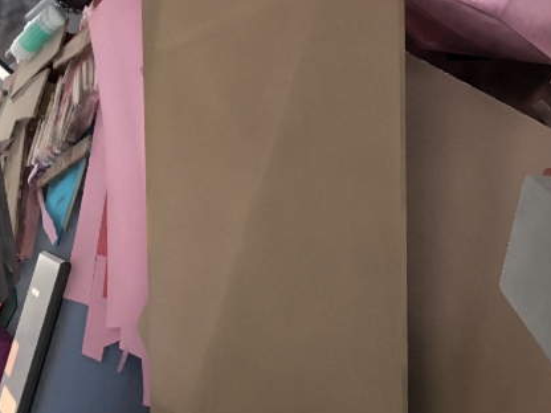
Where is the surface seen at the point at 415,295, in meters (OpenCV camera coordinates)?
(0.042, 0.027, 0.166)

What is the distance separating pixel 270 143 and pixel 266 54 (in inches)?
1.29

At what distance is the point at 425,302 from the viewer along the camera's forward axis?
16.3 centimetres

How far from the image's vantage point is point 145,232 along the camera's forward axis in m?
0.307

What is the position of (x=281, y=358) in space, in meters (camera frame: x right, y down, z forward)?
(0.002, 0.053, 0.191)

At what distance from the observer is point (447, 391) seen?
0.156 meters

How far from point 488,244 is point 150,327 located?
0.577 feet

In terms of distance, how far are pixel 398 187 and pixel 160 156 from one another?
0.453ft

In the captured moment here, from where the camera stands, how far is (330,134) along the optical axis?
169 mm

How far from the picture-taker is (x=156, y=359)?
26.2 centimetres

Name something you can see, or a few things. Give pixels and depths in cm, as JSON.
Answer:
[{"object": "long brown cardboard sheet", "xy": [273, 246], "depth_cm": 19.2}, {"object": "phone", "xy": [27, 356], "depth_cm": 44.1}]

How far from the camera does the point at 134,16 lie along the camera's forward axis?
0.291 metres

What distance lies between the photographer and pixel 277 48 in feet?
0.614

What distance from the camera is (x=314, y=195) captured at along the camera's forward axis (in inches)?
6.92

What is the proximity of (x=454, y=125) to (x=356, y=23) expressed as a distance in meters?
0.043

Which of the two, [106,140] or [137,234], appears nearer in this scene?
[137,234]
